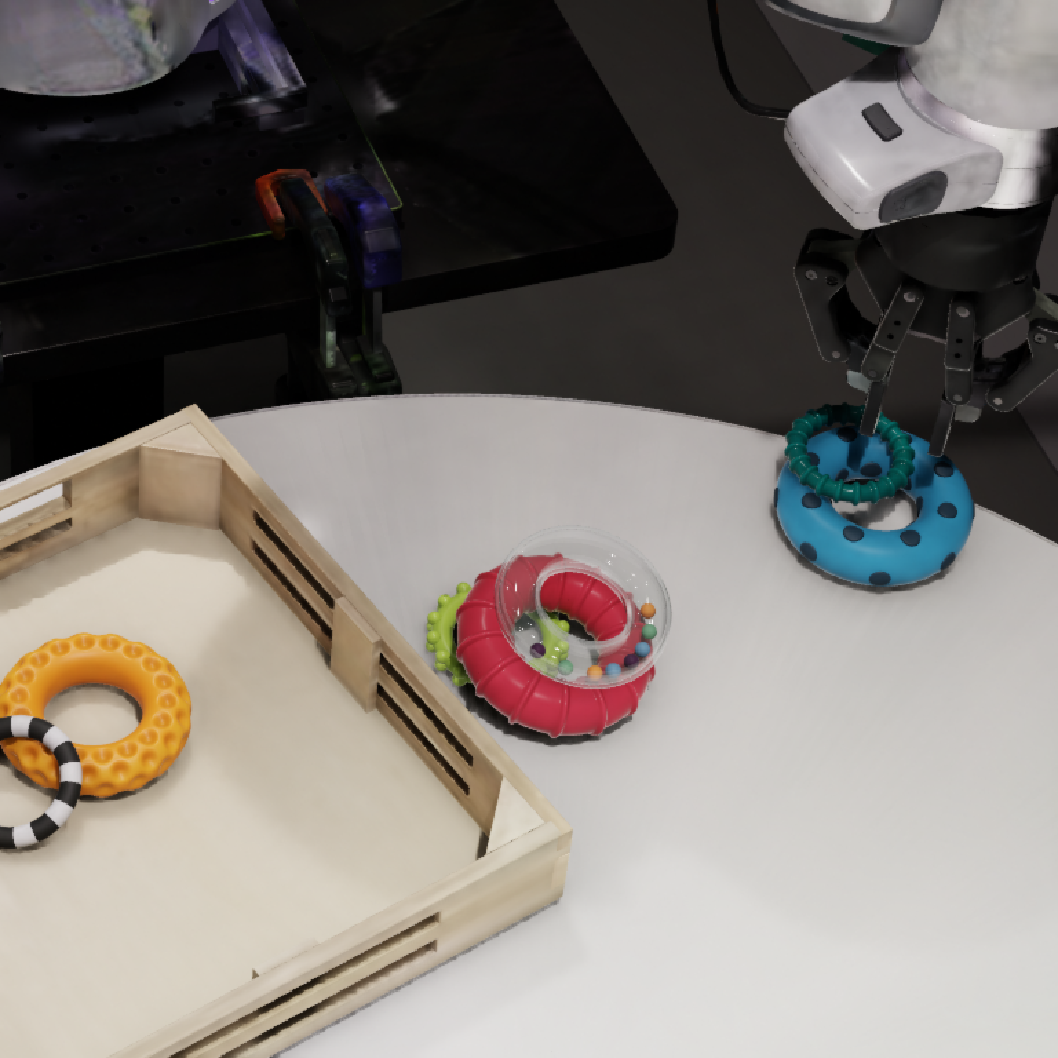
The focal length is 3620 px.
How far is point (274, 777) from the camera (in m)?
1.637
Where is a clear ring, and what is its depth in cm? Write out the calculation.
Position in the image: (540, 637)
Edge pixels: (501, 566), (663, 647)
Span in the image = sqrt((663 - 501)^2 + (647 - 566)^2) = 181 px
Physical span ≈ 8.3 cm
Depth = focal length * physical span / span in the image = 3620 * 8.3 / 181 = 166.0 cm
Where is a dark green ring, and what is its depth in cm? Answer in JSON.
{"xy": [843, 493], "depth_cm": 174.2}
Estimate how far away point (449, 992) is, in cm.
157.0
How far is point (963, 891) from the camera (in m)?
1.632
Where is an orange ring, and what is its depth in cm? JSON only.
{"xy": [150, 693], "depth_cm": 163.7}
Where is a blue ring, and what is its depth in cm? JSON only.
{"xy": [923, 537], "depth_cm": 173.9}
